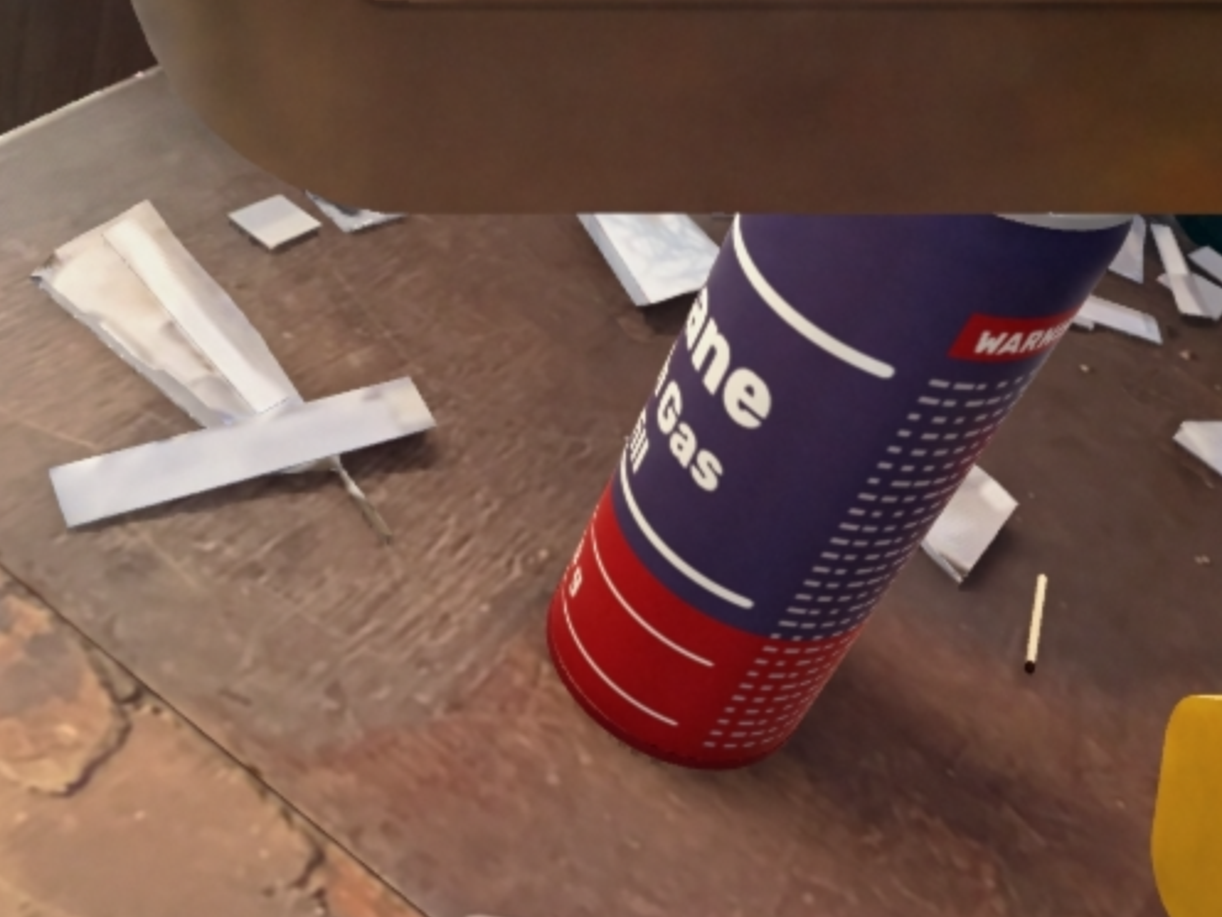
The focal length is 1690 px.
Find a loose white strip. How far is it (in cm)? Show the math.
Position in the image: (131, 486)
Opposite edges: (56, 499), (422, 399)
Size in pixels = √((422 - 56)² + (499 - 399)²) = 379 px
Actual size ≈ 9.8 cm
Distance from the camera = focal length × actual size / size in pixels = 1690 × 9.8 / 379 = 43.7 cm
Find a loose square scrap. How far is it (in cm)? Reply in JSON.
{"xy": [282, 228], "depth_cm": 48.8}
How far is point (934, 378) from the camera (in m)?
0.301
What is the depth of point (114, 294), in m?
0.440
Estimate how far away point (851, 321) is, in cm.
29.9
